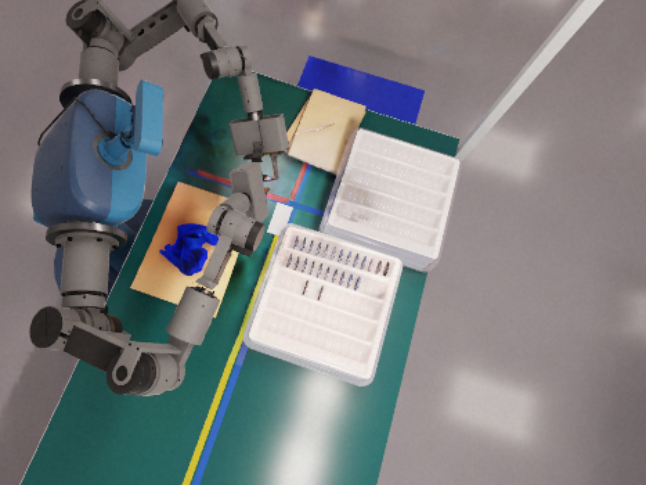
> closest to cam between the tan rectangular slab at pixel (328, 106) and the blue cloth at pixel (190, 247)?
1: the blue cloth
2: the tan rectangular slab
1
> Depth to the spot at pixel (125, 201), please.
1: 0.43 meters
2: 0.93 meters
2
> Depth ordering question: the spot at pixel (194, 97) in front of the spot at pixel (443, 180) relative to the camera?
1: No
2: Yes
1
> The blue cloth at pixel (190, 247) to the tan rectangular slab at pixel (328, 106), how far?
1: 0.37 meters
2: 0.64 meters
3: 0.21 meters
2
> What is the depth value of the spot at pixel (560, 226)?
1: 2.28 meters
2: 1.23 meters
1
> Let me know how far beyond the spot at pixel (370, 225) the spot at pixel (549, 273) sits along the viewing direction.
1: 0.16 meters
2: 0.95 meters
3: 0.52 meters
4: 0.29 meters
2
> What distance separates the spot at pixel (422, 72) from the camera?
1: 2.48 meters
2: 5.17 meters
1
